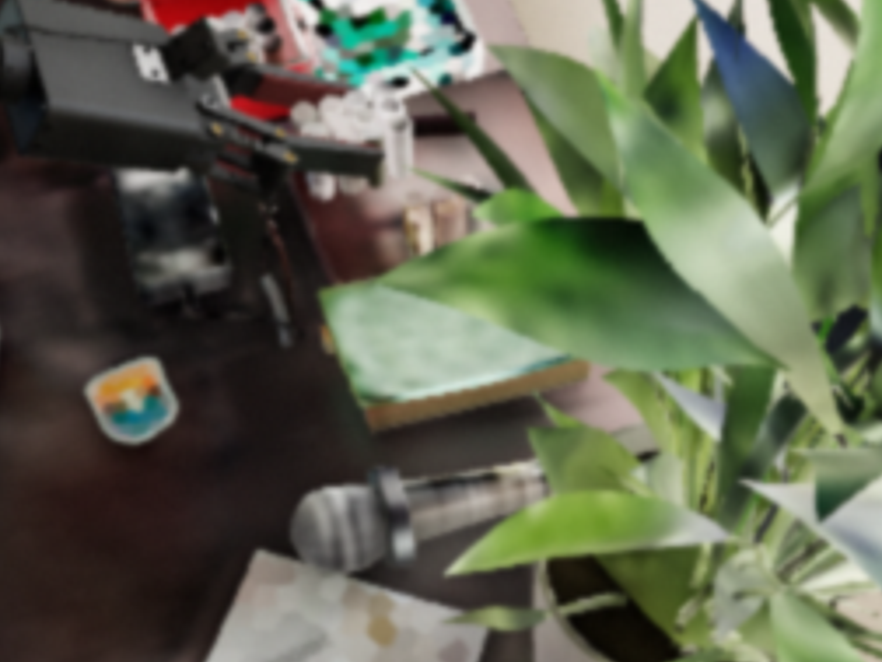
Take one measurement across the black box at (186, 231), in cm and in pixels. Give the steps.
True size ≈ 6.2 cm
Edges: (126, 246), (220, 223)
Apparent size = √((220 − 126)² + (246 − 223)²) = 97 px
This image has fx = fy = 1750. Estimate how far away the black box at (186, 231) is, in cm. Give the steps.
Distance = focal length × true size / apparent size = 1750 × 6.2 / 97 = 111.9 cm
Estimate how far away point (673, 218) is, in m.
0.621
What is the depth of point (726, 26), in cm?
73.6
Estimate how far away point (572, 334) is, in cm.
60.2
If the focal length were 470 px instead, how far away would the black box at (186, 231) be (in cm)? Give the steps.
Distance = focal length × true size / apparent size = 470 × 6.2 / 97 = 30.0 cm
